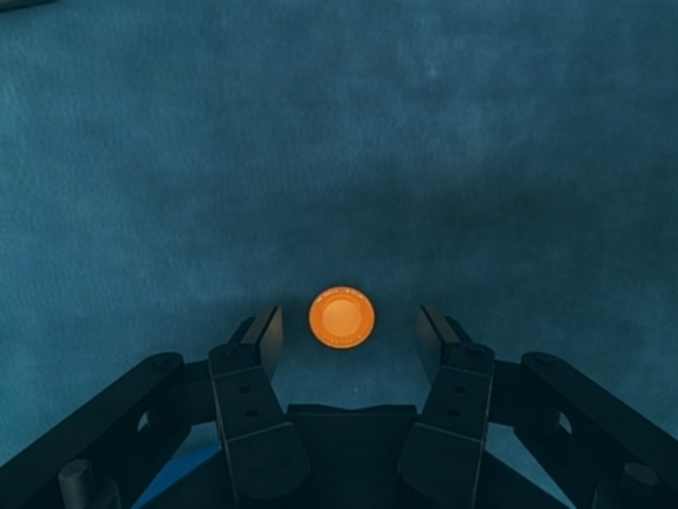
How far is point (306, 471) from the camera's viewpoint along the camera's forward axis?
5.8 centimetres

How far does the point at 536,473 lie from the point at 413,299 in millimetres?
121

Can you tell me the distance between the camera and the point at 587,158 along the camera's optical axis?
0.158 meters

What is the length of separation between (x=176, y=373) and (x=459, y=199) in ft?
0.426

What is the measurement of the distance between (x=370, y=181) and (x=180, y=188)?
0.084 m

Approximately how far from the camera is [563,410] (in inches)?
3.50

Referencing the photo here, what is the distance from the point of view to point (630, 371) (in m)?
0.182

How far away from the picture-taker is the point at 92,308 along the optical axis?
0.572 feet

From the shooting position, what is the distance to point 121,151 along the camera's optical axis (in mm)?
158

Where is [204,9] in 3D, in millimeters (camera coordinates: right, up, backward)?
(-54, 98, -145)

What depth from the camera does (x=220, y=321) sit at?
176 millimetres

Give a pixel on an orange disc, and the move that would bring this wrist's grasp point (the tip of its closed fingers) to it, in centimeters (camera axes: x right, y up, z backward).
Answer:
[336,329], offset (-0.6, -0.3, -1.3)

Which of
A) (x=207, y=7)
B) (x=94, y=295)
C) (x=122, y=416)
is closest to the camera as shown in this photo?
(x=122, y=416)

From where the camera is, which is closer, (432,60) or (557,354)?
(432,60)

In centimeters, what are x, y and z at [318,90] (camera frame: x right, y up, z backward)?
(-0.9, 6.8, -15.2)

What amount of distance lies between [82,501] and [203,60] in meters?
0.150

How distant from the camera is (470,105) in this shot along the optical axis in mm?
154

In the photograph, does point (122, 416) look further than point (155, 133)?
No
